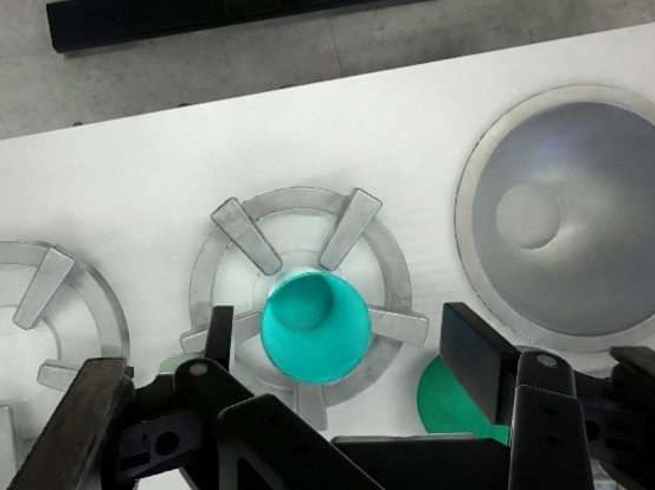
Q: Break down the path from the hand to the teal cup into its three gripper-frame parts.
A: right 13mm; down 42mm; forward 64mm
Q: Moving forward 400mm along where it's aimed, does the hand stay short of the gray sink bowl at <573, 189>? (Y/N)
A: N
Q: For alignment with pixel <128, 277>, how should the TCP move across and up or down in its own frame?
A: left 102mm; down 25mm
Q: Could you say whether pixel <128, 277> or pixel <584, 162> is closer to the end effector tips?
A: pixel <128, 277>
